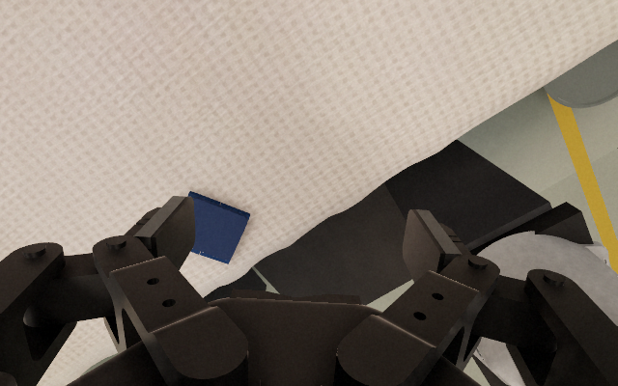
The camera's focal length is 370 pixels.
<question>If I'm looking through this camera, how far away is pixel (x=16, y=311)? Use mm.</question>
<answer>79 mm.</answer>
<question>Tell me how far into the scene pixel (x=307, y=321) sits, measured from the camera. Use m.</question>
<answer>0.079 m.</answer>
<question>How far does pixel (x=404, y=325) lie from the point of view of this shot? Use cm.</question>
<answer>7.1 cm.</answer>
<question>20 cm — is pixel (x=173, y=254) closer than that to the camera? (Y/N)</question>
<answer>Y.</answer>
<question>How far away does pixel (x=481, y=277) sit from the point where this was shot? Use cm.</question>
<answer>9.8 cm.</answer>
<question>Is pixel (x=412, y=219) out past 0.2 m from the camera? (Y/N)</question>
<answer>N.</answer>
